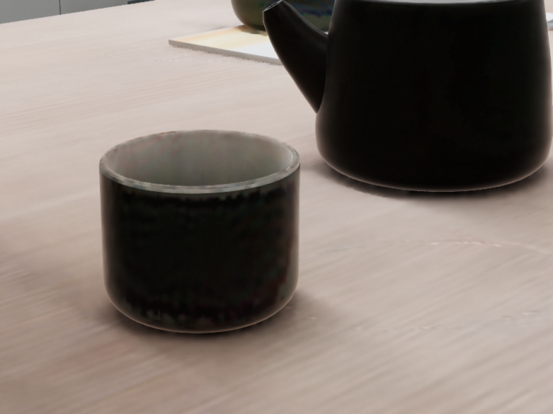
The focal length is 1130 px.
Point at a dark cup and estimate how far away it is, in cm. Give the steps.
Location: (174, 260)
Opposite edges: (101, 231), (299, 231)
Size in pixels = 299 - 101 = 198 px
Actual size ~ 5.5 cm
Distance from the camera = focal length * actual size / size in pixels = 1130 * 5.5 / 198 = 31.4 cm
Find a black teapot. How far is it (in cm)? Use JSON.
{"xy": [382, 94], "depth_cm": 41.3}
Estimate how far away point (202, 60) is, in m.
0.660
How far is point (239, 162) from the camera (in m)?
0.345
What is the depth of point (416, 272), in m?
0.352
